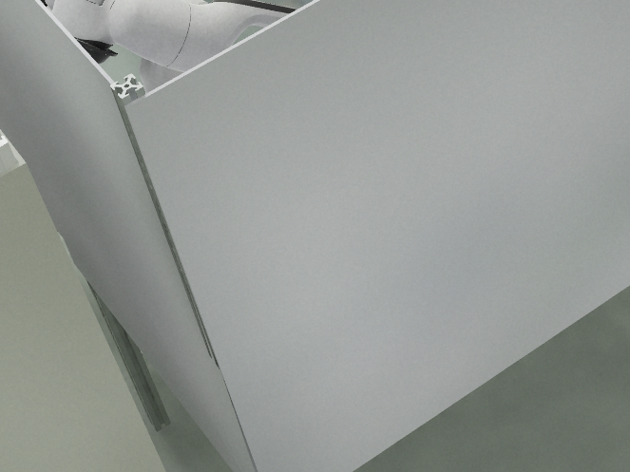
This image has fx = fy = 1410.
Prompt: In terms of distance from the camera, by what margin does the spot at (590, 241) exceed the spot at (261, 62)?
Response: about 0.70 metres

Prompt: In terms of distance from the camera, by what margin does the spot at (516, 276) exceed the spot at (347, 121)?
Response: about 0.48 metres

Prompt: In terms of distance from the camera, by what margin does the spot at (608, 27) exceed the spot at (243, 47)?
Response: about 0.39 metres

